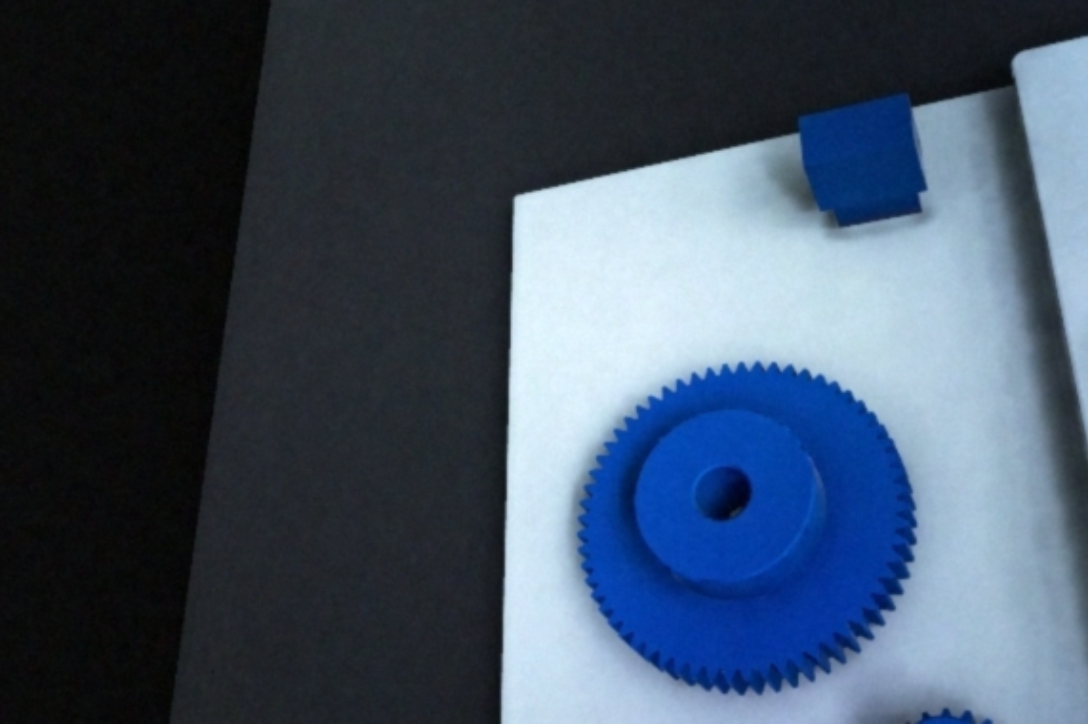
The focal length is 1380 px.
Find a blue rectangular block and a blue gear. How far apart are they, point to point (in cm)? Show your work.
Blue rectangular block: pixel (869, 151), depth ≈ 26.0 cm
Blue gear: pixel (774, 442), depth ≈ 24.7 cm
Difference across the image ≈ 5.8 cm
Depth difference = 26.0 − 24.7 = 1.3 cm
Distance = √(difference across the image² + depth difference²) = √(5.8² + 1.3²) = 5.9 cm
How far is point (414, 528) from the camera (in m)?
0.301
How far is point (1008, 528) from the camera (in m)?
0.244
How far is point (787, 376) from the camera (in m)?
0.263
